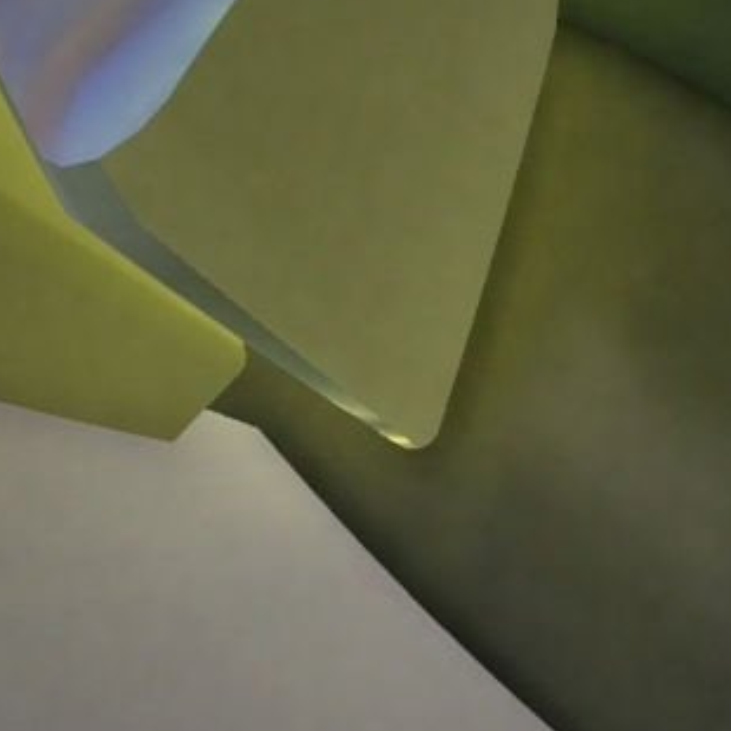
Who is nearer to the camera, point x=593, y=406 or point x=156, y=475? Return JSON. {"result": "point x=156, y=475"}
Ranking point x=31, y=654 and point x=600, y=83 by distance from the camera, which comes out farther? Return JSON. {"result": "point x=600, y=83"}
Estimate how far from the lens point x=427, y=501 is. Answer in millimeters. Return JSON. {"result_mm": 128}
